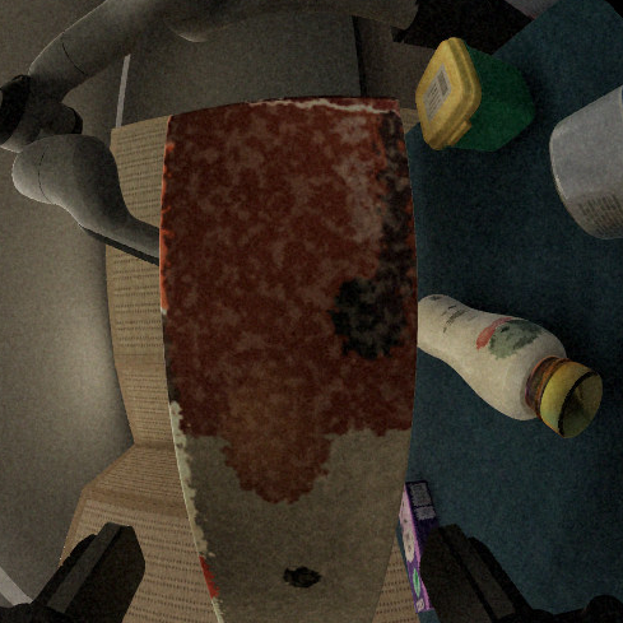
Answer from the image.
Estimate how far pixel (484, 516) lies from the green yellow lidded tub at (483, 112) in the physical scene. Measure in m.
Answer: The distance is about 0.348 m.
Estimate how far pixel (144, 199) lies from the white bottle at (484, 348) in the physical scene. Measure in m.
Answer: The distance is about 1.290 m.
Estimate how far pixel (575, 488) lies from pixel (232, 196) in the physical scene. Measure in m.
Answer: The distance is about 0.248 m.
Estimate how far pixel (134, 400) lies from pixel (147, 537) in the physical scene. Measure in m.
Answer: The distance is about 0.654 m.
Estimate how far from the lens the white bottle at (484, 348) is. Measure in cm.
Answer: Close to 18.3 cm.
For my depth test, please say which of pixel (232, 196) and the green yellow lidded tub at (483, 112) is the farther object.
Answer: The green yellow lidded tub at (483, 112) is more distant.
